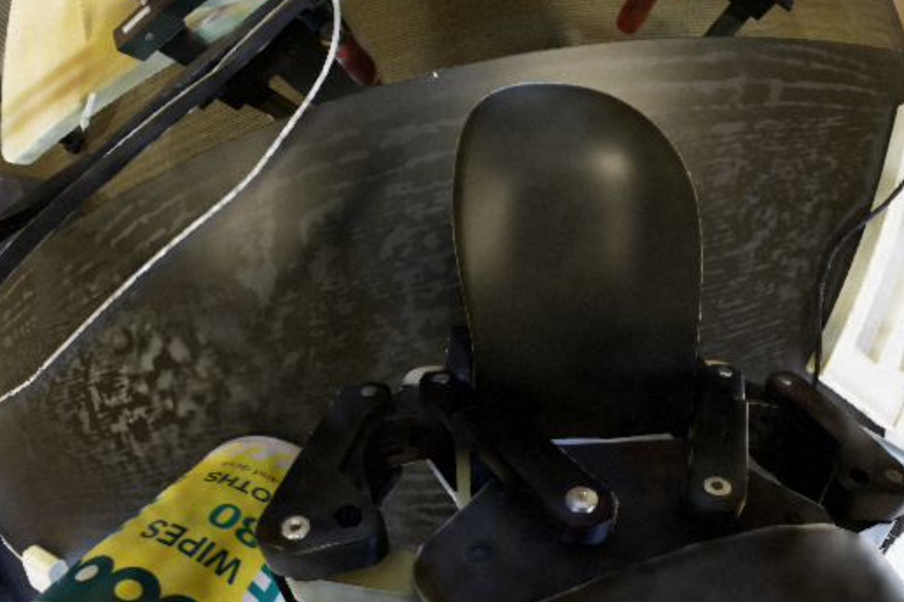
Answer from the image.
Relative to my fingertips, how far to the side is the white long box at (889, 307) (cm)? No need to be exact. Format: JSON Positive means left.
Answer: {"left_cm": -23}
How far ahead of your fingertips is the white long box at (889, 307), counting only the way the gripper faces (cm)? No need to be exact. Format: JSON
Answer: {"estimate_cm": 5}
